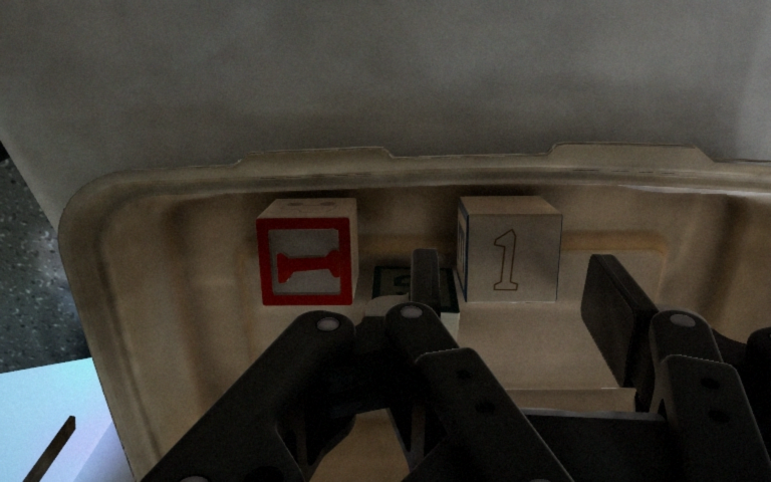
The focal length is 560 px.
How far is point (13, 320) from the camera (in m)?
1.133
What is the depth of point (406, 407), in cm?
12.9
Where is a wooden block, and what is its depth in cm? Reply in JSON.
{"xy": [495, 251], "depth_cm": 17.7}
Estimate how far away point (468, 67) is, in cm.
18.5
